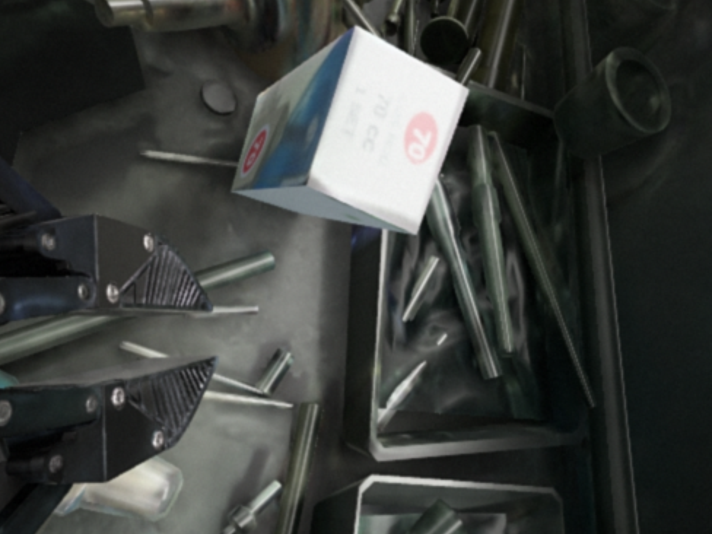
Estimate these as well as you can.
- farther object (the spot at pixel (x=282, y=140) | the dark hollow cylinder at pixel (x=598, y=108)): The dark hollow cylinder at pixel (x=598, y=108)
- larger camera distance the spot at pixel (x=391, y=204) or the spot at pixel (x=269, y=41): The spot at pixel (x=269, y=41)
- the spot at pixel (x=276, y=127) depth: 0.226 metres
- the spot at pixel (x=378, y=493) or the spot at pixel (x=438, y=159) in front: The spot at pixel (x=438, y=159)
